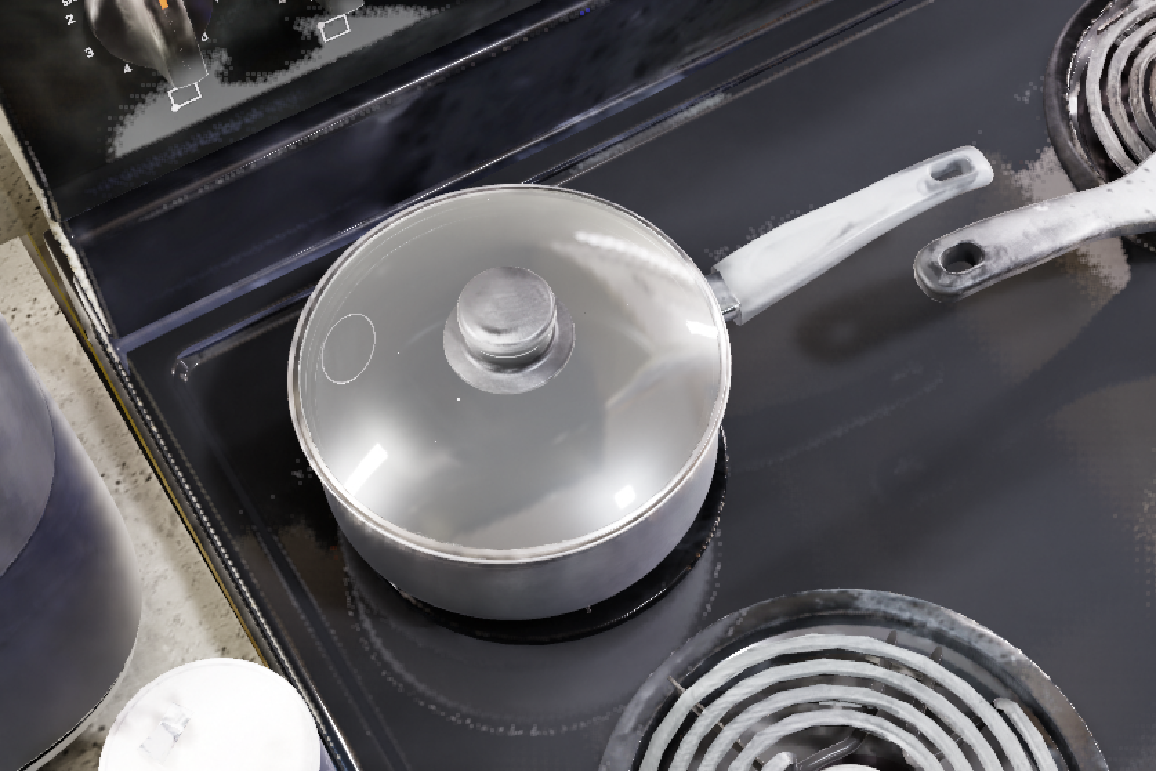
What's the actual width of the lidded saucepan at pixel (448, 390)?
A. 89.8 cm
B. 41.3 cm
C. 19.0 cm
C. 19.0 cm
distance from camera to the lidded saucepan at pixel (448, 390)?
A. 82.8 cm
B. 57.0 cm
A. 82.8 cm
